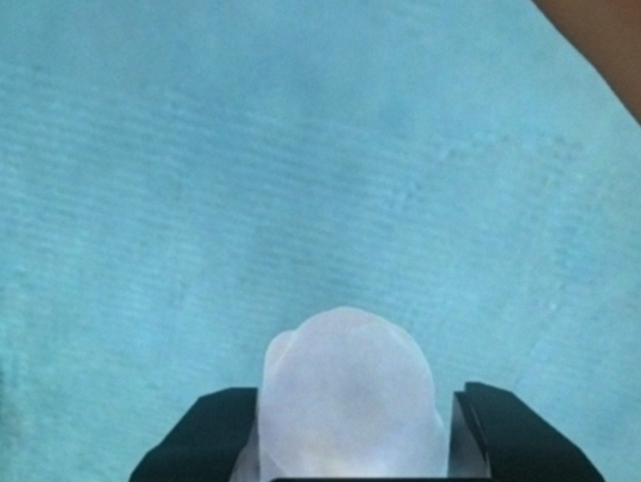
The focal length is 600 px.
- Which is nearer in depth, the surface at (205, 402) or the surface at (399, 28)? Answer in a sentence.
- The surface at (205, 402) is closer.
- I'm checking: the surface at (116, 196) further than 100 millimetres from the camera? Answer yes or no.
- yes
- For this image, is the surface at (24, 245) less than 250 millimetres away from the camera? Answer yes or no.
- yes
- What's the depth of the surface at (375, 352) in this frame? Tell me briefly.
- Estimated at 114 millimetres.
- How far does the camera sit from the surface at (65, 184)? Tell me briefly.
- 163 millimetres from the camera.
